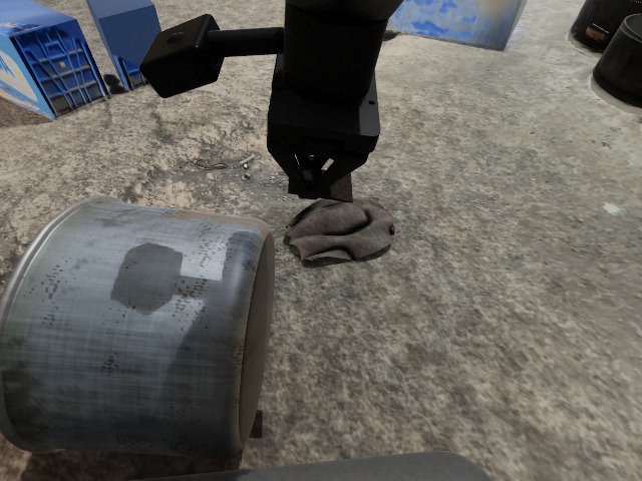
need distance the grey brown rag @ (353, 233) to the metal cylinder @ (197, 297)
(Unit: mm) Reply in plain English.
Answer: Somewhere around 390 millimeters.
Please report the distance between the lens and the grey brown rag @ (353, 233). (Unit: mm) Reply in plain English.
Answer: 626 millimeters, roughly.
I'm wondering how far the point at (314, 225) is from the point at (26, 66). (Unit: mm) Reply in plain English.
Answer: Straight line: 746 millimeters.
